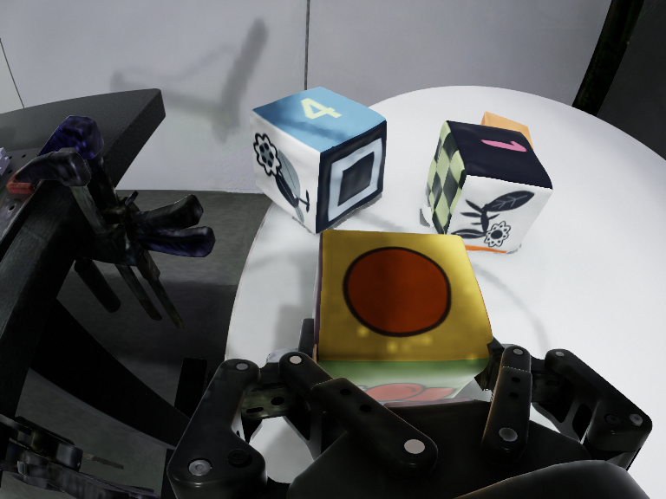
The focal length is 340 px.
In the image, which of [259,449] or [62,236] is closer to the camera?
[259,449]

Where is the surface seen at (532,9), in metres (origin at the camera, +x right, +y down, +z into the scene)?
(0.615, -0.738, 0.743)

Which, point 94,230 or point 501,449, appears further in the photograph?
point 94,230

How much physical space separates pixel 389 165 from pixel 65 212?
303 mm

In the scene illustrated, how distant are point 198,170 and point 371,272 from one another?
127.7 cm

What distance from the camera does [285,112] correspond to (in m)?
0.236

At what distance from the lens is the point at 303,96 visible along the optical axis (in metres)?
0.254

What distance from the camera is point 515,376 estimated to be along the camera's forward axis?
0.094 meters

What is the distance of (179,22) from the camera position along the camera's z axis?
80.6 cm

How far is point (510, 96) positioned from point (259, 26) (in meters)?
0.733

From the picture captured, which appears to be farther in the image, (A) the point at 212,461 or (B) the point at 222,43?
(B) the point at 222,43

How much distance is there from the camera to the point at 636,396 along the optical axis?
182 millimetres

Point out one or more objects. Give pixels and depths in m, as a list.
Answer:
- blue-topped patterned cube [325, 167]: 0.222 m

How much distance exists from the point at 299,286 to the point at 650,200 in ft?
1.789

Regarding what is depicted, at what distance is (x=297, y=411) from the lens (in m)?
0.114

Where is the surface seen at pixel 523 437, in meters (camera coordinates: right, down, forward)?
(0.048, 0.047, 0.067)

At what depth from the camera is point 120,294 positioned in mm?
1007

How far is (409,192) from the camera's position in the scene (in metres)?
0.311
